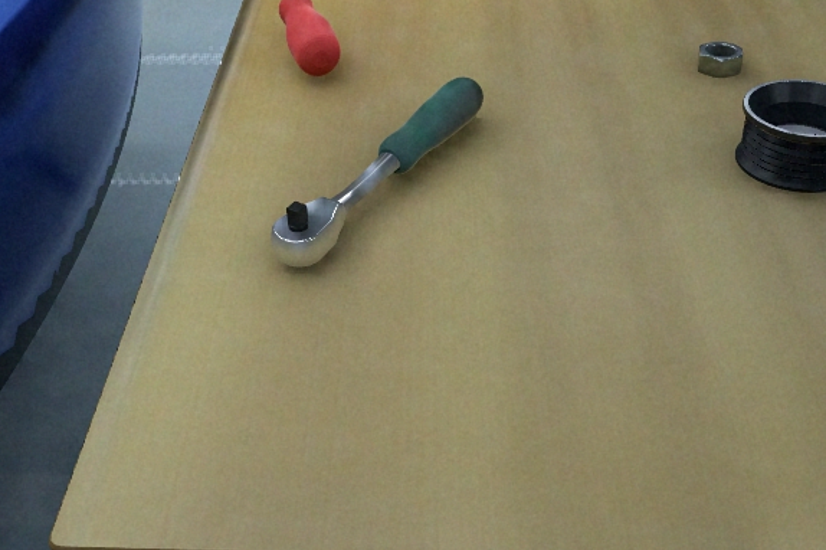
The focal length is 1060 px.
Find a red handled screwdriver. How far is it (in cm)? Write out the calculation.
Position in the image: (301, 25)
Endpoints: (286, 35), (326, 18)
Size in pixels = sqrt((326 - 286)**2 + (35 - 18)**2) = 43 px
True size ~ 2.5 cm
Depth = focal length * true size / size in pixels = 1060 * 2.5 / 43 = 61.6 cm
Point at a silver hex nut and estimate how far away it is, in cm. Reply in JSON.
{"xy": [715, 66], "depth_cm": 57.3}
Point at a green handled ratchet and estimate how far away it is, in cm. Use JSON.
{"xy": [311, 233], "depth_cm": 44.8}
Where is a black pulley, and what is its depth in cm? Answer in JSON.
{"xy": [799, 115], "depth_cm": 50.6}
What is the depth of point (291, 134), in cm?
55.4
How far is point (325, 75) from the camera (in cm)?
60.8
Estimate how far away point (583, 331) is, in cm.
41.2
